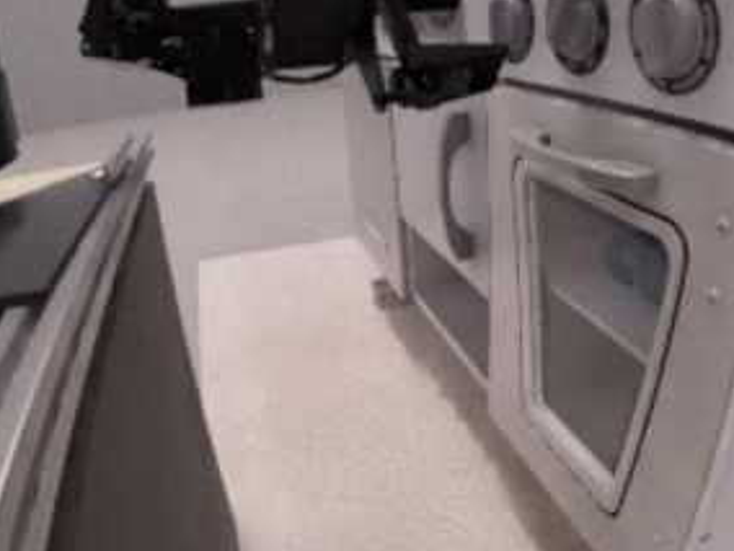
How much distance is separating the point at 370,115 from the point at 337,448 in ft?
1.332

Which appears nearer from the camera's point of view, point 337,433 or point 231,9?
point 231,9

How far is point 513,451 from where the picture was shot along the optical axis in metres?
0.635

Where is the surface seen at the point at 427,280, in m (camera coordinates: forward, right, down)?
(0.756, 0.075, 0.007)

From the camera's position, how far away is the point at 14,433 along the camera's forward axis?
0.327 feet

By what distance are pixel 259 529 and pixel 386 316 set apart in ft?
1.453

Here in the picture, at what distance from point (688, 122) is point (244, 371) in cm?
62.8

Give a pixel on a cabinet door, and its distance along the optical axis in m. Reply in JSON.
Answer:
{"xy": [463, 210], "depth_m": 0.516}

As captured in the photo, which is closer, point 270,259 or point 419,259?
point 419,259

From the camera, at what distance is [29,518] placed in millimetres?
96

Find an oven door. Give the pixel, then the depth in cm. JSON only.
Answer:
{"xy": [611, 314], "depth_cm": 33.2}

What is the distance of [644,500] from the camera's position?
317 millimetres

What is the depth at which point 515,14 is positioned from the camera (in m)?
0.345

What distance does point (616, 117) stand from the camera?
11.29 inches

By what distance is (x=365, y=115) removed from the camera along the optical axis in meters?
0.778

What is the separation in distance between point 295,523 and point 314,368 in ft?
0.926

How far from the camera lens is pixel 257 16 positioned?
9.89 inches

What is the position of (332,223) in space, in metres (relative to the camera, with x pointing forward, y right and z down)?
(1.347, -0.077, -0.114)

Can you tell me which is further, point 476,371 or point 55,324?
point 476,371

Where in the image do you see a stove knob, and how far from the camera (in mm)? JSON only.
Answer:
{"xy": [683, 3], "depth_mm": 210}
